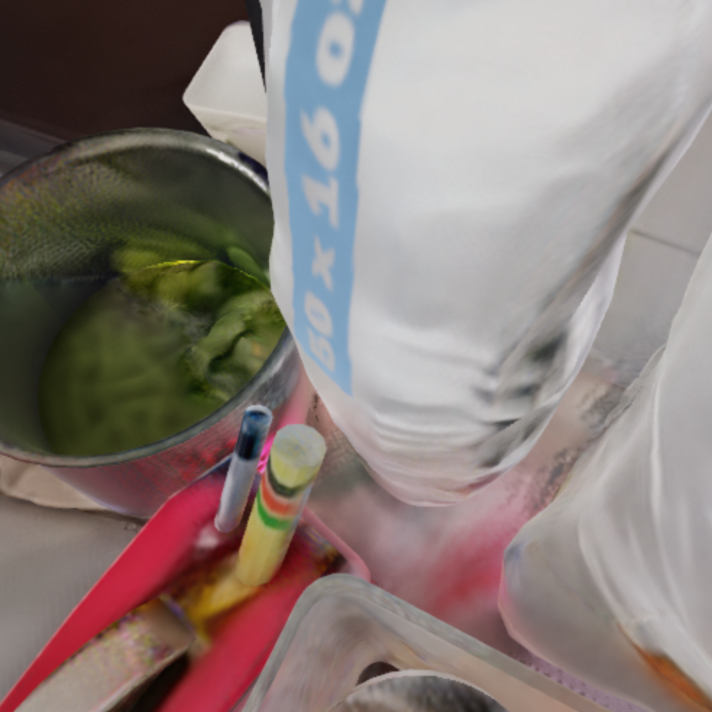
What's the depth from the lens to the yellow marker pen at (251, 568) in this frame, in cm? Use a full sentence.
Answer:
The distance between the lens and the yellow marker pen at (251, 568) is 24.6 centimetres.
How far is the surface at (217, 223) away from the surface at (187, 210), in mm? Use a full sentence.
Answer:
Between the surface at (217, 223) and the surface at (187, 210), the distance is 16 millimetres.
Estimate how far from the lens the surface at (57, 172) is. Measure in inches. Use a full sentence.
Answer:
The estimated depth of the surface at (57, 172) from the camera is 13.2 inches.
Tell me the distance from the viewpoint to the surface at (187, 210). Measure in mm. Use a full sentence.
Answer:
From the lens, the surface at (187, 210) is about 367 millimetres away.
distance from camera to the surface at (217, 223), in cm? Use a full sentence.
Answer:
From the viewpoint of this photo, the surface at (217, 223) is 36.9 centimetres away.
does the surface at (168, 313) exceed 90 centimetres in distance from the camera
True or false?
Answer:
false
